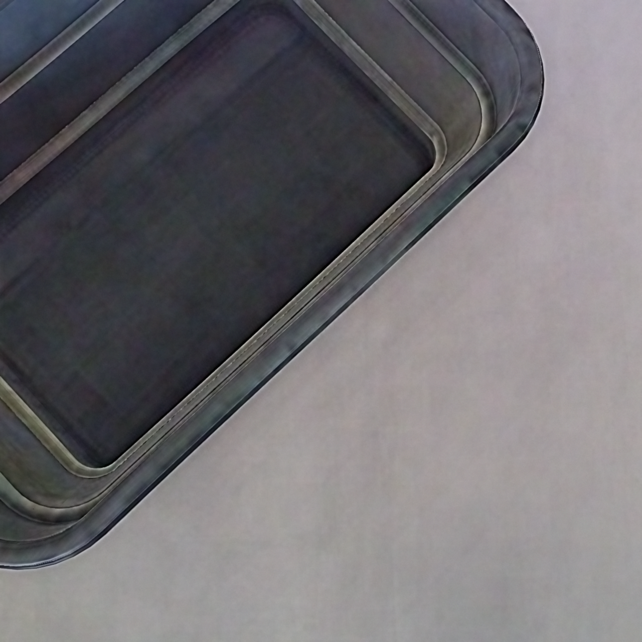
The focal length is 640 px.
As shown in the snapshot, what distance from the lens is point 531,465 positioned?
0.651ft

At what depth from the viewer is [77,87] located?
0.586 feet

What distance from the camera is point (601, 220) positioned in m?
0.21

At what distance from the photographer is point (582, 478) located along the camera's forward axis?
0.651ft

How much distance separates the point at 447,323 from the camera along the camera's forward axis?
0.20 metres

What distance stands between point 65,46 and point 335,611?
0.570 ft

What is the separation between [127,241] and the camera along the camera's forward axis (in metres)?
0.20

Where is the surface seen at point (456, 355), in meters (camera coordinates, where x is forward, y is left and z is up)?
(0.202, -0.043, -0.011)

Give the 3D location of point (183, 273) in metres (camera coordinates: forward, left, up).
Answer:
(0.200, 0.043, 0.015)

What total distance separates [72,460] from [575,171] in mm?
178

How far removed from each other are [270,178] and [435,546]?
125mm

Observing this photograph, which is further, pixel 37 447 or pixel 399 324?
pixel 399 324

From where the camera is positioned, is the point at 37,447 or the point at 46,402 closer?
the point at 37,447

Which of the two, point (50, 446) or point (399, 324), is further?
point (399, 324)

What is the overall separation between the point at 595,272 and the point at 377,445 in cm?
9.0

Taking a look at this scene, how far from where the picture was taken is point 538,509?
0.20 meters

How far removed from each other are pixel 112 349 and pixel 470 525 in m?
0.12

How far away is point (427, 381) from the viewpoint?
20.1 centimetres

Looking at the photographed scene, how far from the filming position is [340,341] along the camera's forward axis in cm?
20.1

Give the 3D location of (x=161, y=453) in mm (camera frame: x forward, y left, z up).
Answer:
(134, 33, -28)

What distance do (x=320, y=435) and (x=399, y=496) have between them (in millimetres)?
30
